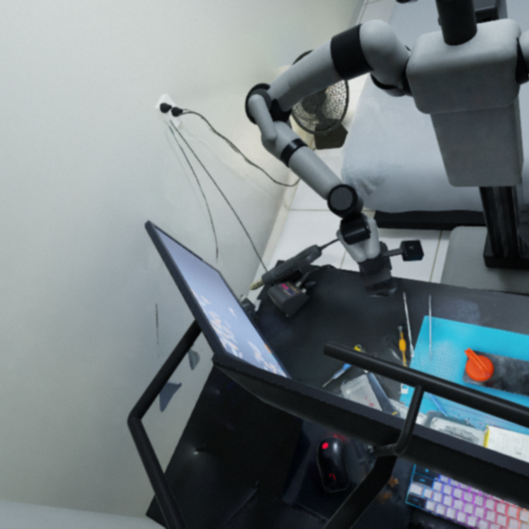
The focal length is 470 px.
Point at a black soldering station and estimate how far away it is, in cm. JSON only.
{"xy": [289, 301], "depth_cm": 127.5}
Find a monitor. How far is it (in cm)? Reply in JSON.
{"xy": [217, 313], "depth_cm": 99.2}
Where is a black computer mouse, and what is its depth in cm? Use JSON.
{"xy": [335, 452], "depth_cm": 103.8}
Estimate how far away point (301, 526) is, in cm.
102.4
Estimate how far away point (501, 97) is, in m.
0.878
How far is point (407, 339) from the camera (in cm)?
113.4
